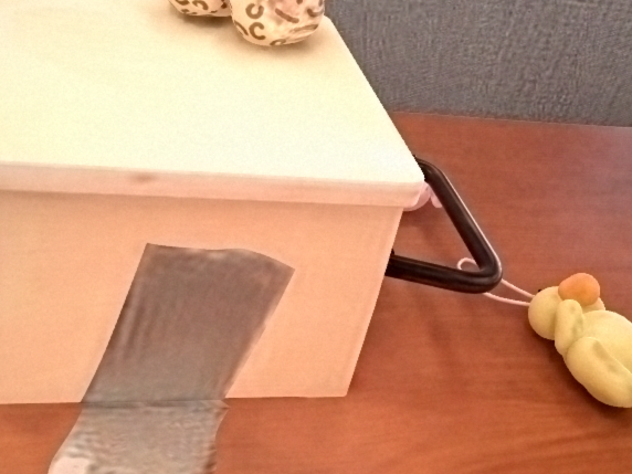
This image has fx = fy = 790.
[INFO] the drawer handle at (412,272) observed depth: 0.30m
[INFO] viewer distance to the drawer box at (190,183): 0.23m
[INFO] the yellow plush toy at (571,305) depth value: 0.33m
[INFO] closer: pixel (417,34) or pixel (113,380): pixel (113,380)
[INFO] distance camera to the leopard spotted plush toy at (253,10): 0.30m
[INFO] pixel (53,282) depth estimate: 0.25m
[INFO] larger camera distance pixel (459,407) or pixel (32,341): pixel (459,407)
